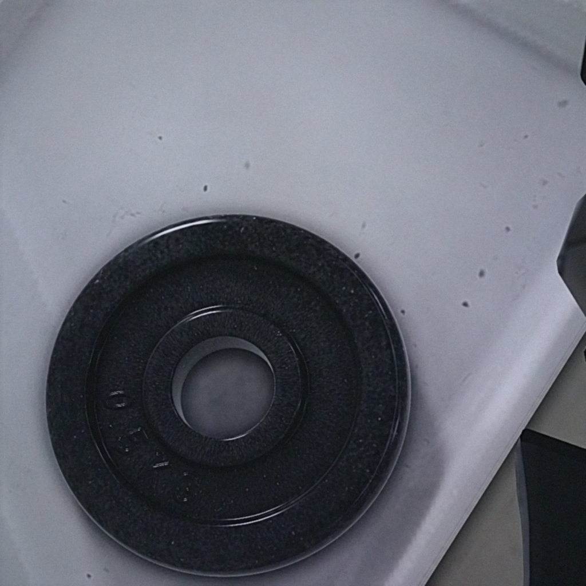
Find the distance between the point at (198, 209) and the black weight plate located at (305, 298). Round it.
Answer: 4 centimeters
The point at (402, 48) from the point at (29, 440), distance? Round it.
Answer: 15 centimeters
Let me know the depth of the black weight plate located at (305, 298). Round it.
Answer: 51 centimeters
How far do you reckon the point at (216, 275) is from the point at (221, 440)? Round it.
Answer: 4 centimeters
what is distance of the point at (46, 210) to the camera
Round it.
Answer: 54 centimeters
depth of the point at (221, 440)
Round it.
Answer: 50 centimeters
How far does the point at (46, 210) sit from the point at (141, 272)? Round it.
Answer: 4 centimeters
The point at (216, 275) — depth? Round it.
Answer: 52 centimeters
